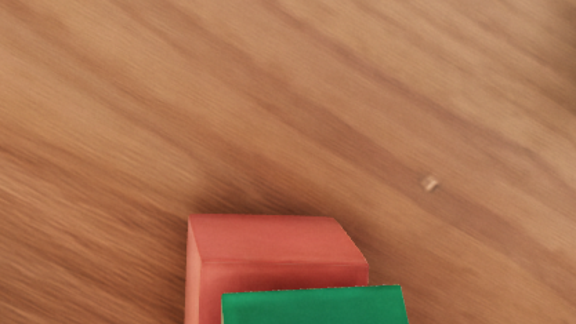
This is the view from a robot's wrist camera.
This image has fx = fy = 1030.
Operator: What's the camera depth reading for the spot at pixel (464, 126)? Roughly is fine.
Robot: 0.21m
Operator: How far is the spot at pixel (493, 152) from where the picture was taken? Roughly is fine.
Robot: 0.21m
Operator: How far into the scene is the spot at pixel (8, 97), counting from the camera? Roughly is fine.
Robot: 0.19m
